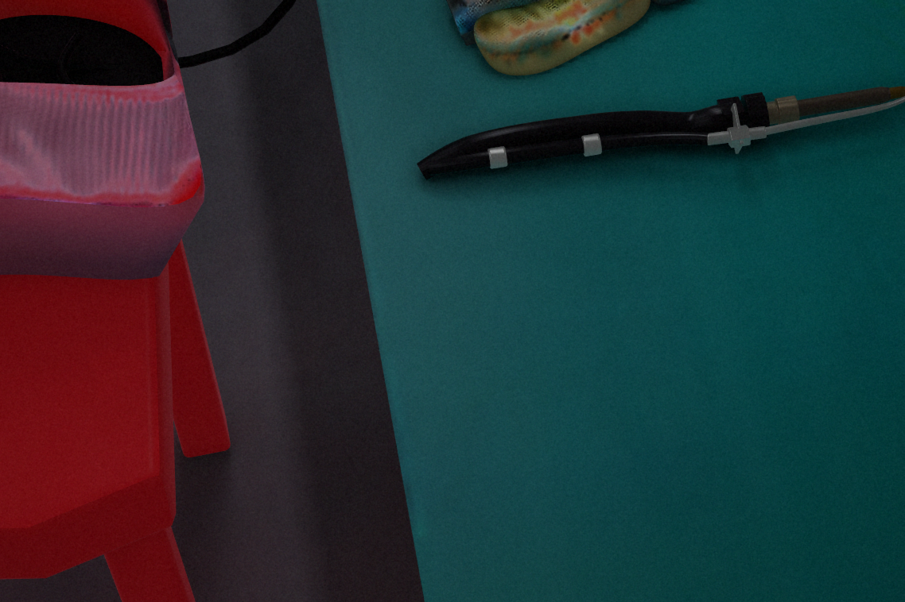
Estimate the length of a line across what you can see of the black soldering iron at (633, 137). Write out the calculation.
True span: about 19.5 cm
Edge pixels: (417, 165), (900, 103)
Apparent span = sqrt((900 - 417)^2 + (165 - 103)^2) = 487 px
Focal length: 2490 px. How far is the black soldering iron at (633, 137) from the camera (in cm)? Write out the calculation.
Distance from the camera = focal length * true span / apparent span = 2490 * 19.5 / 487 = 99.7 cm
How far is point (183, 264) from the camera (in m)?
1.618
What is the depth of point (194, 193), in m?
1.246
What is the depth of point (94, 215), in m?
1.254
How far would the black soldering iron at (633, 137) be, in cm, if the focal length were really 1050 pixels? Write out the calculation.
Distance from the camera = focal length * true span / apparent span = 1050 * 19.5 / 487 = 42.0 cm
